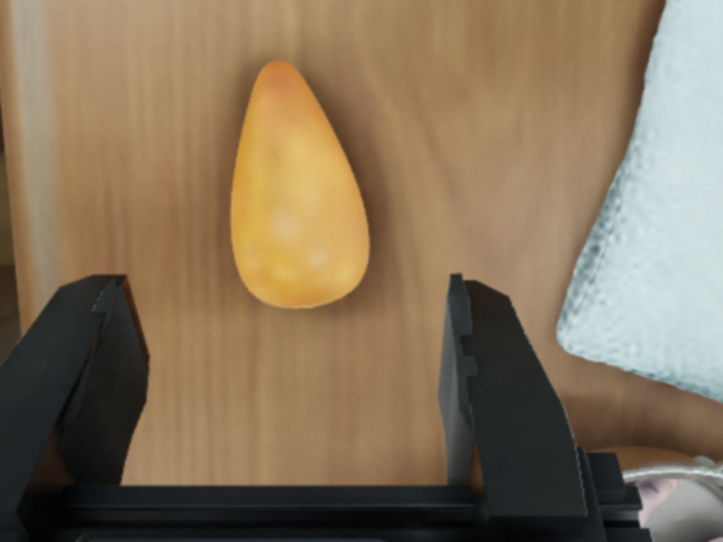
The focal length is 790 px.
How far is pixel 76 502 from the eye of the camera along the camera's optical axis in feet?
0.346

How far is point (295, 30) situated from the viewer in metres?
0.193

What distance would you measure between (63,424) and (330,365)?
10.8 centimetres

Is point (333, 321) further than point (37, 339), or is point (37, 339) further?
point (333, 321)

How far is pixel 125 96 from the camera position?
196 millimetres

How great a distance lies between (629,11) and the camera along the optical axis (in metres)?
0.193

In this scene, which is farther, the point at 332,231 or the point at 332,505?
the point at 332,231

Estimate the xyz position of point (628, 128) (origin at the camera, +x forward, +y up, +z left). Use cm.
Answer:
(19.8, 3.6, -6.7)

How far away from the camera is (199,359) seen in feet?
0.686

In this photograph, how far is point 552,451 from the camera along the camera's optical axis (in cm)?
10.0

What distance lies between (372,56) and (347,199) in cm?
4.2

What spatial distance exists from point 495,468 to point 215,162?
126 mm

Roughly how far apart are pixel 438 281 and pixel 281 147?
57 mm

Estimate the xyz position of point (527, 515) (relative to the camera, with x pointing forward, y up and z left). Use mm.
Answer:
(93, -28, -19)

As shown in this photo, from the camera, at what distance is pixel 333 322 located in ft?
0.680

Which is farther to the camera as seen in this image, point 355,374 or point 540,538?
point 355,374

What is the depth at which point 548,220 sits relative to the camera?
0.202m

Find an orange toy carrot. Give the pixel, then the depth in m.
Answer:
[287, 148], 0.174 m
